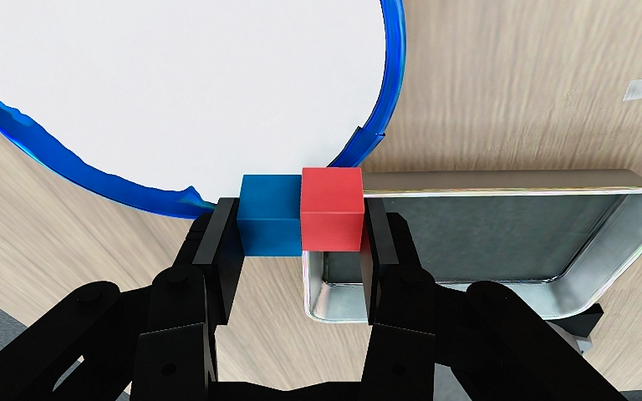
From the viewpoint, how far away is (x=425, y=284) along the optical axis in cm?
10.1

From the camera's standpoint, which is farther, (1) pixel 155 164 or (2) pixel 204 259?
(1) pixel 155 164

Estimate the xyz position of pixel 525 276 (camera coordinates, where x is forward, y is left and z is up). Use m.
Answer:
(0.304, -0.145, -0.054)

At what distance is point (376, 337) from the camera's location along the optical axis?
81mm

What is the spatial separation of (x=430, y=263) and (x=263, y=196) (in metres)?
0.182

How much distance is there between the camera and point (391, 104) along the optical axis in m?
0.146

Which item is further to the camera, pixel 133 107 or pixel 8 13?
pixel 133 107

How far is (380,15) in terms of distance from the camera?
128 mm

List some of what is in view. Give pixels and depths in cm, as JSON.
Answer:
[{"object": "red block", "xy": [333, 205], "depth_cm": 13.2}, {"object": "grey tray", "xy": [599, 274], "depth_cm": 27.0}, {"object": "blue block", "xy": [274, 195], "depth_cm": 13.9}]

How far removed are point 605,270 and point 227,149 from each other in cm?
24.0

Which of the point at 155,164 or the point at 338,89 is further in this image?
the point at 155,164

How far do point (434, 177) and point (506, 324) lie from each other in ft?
0.443

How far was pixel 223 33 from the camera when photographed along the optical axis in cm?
16.0

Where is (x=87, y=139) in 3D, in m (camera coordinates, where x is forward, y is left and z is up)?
(0.170, 0.093, 0.025)

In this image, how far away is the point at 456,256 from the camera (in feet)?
0.930

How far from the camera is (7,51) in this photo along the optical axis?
14.2 cm

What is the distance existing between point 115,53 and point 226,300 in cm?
10.8

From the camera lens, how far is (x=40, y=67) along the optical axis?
153 millimetres
